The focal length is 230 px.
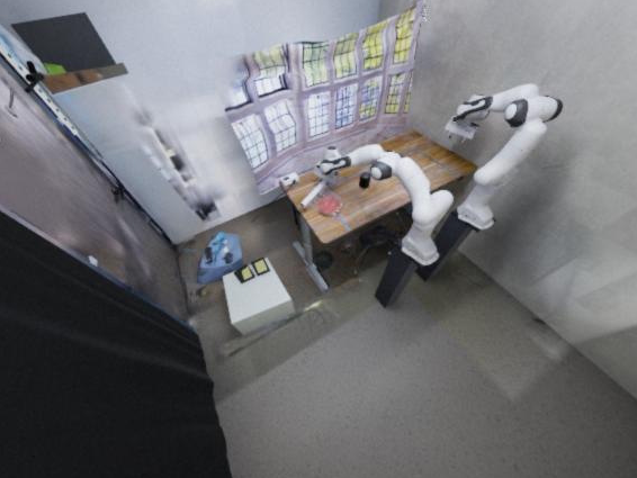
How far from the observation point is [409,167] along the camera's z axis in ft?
3.797

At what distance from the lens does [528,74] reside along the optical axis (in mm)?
1443

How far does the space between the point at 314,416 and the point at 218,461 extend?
0.647 m

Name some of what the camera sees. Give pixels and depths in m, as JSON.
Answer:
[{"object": "plastic film", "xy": [335, 205], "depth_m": 1.639}, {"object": "white rectangular box", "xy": [252, 282], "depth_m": 1.964}, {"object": "blue box", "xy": [214, 274], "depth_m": 2.171}]

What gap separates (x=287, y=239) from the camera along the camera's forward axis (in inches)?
103.30

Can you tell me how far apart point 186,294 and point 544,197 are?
3.051m

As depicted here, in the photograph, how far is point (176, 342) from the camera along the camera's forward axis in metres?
1.545

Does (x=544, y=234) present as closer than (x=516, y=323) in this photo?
Yes

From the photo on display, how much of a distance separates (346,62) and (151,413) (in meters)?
2.252

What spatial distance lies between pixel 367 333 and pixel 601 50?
216.3cm

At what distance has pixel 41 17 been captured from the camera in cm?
111.2

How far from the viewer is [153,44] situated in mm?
1415

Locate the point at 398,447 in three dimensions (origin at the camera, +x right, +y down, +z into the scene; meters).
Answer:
(0.518, 1.369, 1.607)

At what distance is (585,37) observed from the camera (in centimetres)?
120.7

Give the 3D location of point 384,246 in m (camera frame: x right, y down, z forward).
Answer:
(0.693, 0.077, 2.538)

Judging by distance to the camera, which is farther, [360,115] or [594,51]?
[360,115]

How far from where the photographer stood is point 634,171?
1290 mm

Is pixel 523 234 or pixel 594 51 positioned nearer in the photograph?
pixel 594 51
